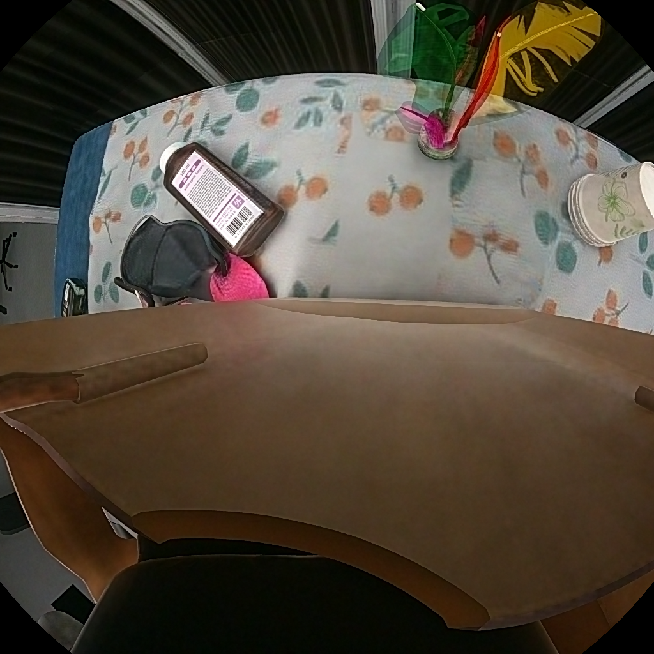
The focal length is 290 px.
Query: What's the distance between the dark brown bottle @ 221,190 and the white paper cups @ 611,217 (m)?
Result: 0.348
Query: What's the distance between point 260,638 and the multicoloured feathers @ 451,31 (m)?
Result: 0.184
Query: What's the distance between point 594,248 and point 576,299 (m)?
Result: 0.061
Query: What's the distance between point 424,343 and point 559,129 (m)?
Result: 0.315
